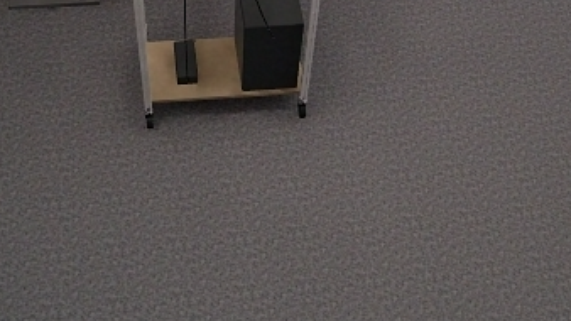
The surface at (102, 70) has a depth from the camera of 2.6 m.
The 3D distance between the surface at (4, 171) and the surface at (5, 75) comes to 0.3 m.
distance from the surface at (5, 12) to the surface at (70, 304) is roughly 1.0 m
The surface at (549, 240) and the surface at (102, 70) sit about 1.4 m from each other.
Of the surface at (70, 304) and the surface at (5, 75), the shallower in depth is the surface at (70, 304).
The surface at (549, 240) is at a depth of 2.4 m.
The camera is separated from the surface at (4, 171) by 2.4 m.
